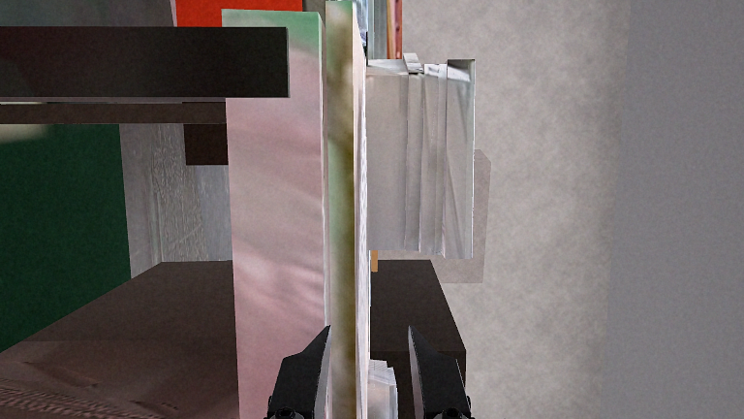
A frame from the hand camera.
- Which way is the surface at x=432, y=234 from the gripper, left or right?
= right
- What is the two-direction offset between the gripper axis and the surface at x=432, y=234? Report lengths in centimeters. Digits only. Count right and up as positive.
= (6, -8)
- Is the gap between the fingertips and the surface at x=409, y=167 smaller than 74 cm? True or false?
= true
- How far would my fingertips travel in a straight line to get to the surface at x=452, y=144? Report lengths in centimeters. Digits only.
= 33
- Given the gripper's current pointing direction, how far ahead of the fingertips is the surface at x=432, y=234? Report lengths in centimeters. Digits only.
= 34
